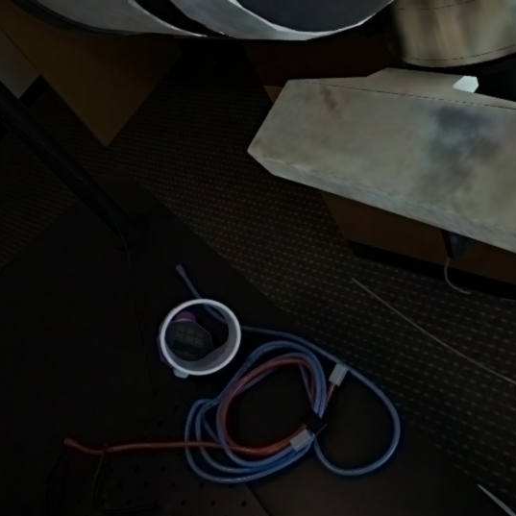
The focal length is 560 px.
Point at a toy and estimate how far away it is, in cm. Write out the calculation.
Location: (198, 349)
Edges: (157, 345), (240, 328)
Apparent span = √((240 − 157)² + (345 − 328)²) = 85 px
Actual span ≈ 10.3 cm
Depth = focal length × actual span / apparent span = 560 × 10.3 / 85 = 67.9 cm
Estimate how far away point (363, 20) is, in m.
0.148
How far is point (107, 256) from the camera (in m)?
0.894
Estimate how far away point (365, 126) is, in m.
0.212
